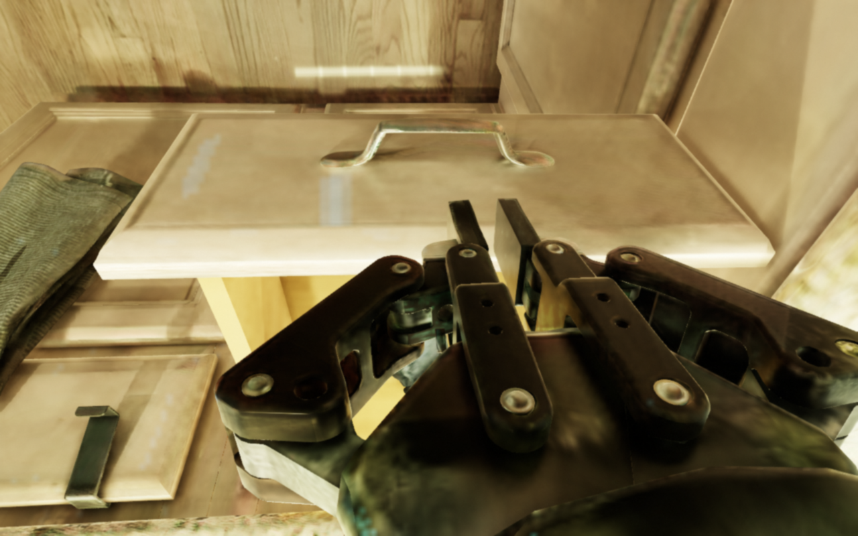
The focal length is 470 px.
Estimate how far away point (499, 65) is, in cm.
83.7
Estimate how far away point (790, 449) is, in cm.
7.4
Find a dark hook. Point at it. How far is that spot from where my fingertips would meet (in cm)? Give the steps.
Where the fingertips would meet: at (480, 228), depth ≈ 17.1 cm
Dark hook: at (79, 482), depth ≈ 37.9 cm
Ahead = object depth - fingertip depth = 37.9 - 17.1 = 20.8 cm
Right of the fingertips ≈ -30.2 cm
Down from the fingertips ≈ 18.8 cm
Straight-line distance = √(ahead² + right² + down²) = √(20.8² + (-30.2)² + 18.8²) = 41.2 cm
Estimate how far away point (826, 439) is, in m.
0.08
